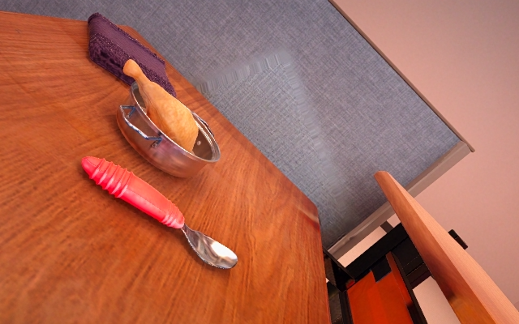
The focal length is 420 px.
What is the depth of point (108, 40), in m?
0.435
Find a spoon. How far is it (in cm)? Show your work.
Pixel: (116, 176)
Edges: (84, 157), (235, 265)
Size in pixels = sqrt((235 - 84)^2 + (265 - 157)^2) = 186 px
True size: about 13.1 cm
Depth = focal length * true size / size in pixels = 420 * 13.1 / 186 = 29.6 cm
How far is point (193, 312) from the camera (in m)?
0.253
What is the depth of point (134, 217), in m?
0.278
